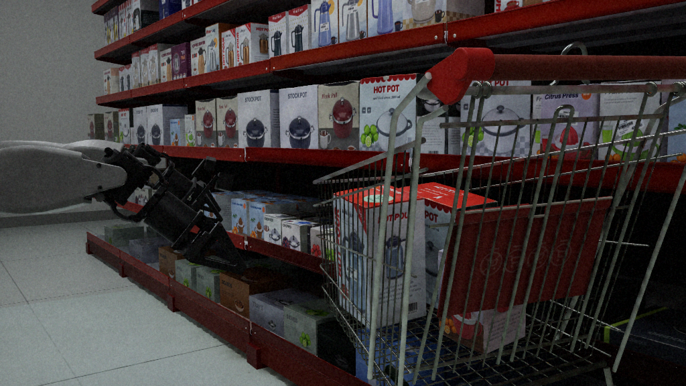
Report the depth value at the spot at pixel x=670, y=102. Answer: 85.8 centimetres
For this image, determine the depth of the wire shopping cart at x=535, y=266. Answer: 89.0 centimetres
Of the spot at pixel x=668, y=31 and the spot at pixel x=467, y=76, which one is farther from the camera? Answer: the spot at pixel x=668, y=31
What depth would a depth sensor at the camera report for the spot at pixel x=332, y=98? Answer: 176.0 centimetres
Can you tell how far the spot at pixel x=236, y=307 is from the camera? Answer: 246.3 centimetres
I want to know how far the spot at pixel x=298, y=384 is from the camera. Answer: 199.4 centimetres
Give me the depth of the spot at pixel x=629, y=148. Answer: 86.8 centimetres
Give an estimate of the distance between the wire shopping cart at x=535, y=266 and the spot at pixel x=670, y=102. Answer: 29.7 centimetres
